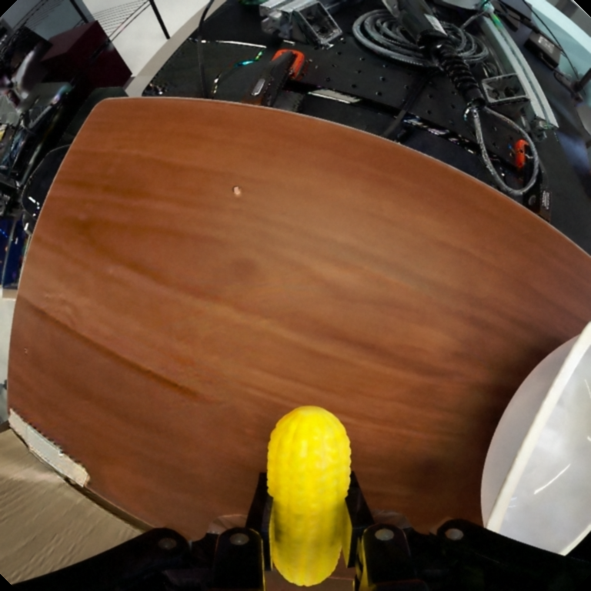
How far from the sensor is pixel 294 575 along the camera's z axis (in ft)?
0.222

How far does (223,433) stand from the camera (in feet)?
0.510

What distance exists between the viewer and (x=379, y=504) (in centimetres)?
15.0

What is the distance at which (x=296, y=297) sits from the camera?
6.34 inches

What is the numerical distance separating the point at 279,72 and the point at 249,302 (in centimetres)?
20.4

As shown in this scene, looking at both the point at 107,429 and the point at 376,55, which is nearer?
the point at 107,429

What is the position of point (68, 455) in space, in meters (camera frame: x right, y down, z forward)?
(-0.193, 0.136, 0.153)

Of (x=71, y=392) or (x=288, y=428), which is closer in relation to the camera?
(x=288, y=428)

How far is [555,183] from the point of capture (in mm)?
212

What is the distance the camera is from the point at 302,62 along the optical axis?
20.6 centimetres

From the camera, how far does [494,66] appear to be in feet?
0.667

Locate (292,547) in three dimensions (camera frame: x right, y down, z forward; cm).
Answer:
(-0.1, 8.7, 6.9)

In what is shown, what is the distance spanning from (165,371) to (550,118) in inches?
16.78

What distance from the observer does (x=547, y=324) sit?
0.157 meters

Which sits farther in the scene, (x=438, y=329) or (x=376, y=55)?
(x=376, y=55)

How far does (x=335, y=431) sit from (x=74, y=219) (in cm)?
23.1

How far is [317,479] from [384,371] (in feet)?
0.320
